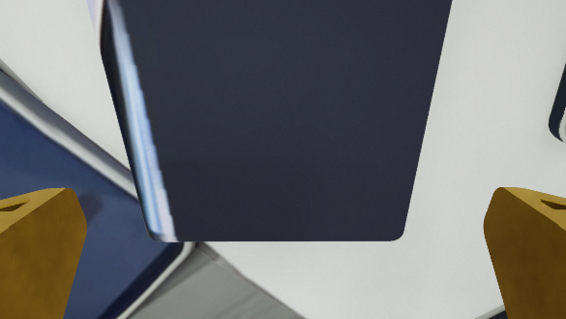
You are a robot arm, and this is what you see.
Q1. From the jaws, how far left or right is the spot at pixel (168, 147) (cm)?
A1. Left 3.3 centimeters

Q2. Say whether the spot at pixel (431, 25) is left of the gripper.
A2. Nope

Q3. If the end effector travels 5 centimeters straight along where it's pointed, does it stop short of the spot at pixel (168, 147)?
A3. Nope

Q4. Which way, and how far, should the hand shift sideways to be centered on the spot at pixel (110, 78) (cm)?
A4. Left 4.5 centimeters

